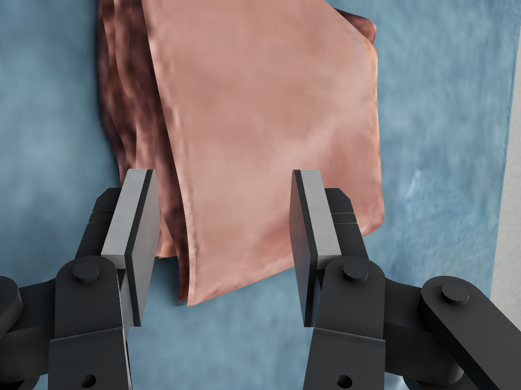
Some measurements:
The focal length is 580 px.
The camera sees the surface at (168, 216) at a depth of eight inches.
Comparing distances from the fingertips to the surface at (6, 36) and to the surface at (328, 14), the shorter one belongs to the surface at (6, 36).
